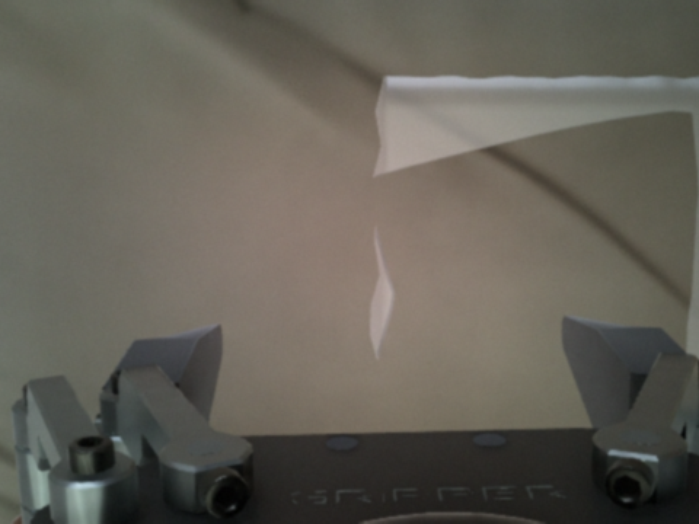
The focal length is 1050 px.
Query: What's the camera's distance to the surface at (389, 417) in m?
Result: 0.335 m.
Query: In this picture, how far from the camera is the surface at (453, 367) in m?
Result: 0.327 m.
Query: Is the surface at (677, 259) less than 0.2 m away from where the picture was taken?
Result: No.
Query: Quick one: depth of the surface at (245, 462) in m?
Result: 0.123 m.
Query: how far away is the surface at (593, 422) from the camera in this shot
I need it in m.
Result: 0.202 m.
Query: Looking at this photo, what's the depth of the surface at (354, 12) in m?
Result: 0.310 m.
